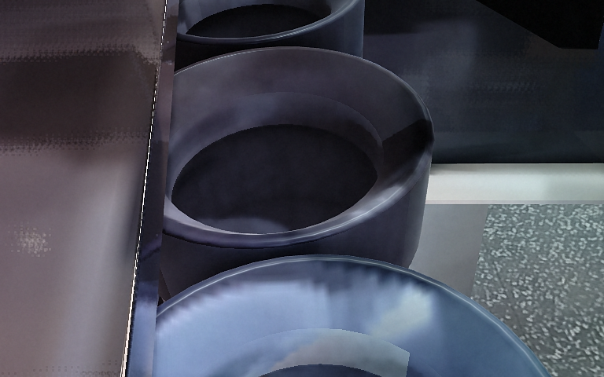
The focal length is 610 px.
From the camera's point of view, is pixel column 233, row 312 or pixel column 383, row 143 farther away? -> pixel column 383, row 143
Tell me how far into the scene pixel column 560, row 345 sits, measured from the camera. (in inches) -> 62.9
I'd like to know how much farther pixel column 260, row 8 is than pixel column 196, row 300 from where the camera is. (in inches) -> 5.7
